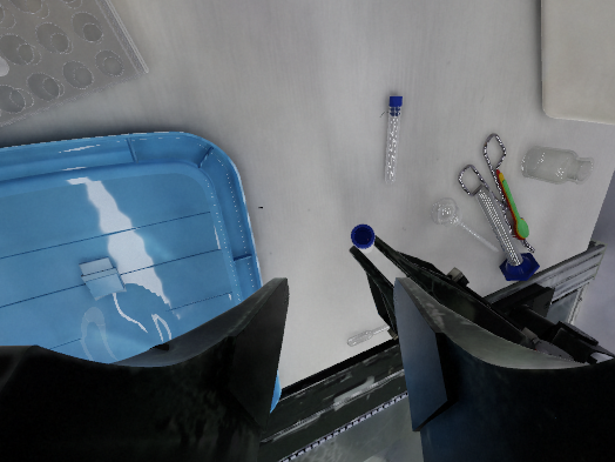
Operator: How far is the spot at column 22, row 158 from me, looking through this camera? (in mm)
Robot: Around 240 mm.
Operator: What's the range from the camera to the spot at column 86, row 255? (in mm)
Robot: The camera is 268 mm from the spot at column 86, row 255.
Operator: Less than 200 mm from the camera: is that where the small clear glass flask at column 563, row 160 is? Yes or no?
Robot: No.
Operator: How far back from the lens is the clear measuring cylinder at column 512, row 266? (in mm)
Robot: 483 mm from the camera.
Operator: At what distance from the camera does the spot at column 356, row 161 appear? (in mm)
Robot: About 345 mm.
Operator: How far away from the viewer does the glass thistle funnel at column 444, row 208 sit? (in mm)
Robot: Looks like 413 mm.
Operator: what is distance between the glass thistle funnel at column 444, row 208 and the small clear glass flask at column 563, row 160
(in mm)
Robot: Estimated: 161 mm.
Operator: Estimate how far from the lens the spot at column 411, row 320 is. (in mm)
Robot: The depth is 107 mm.
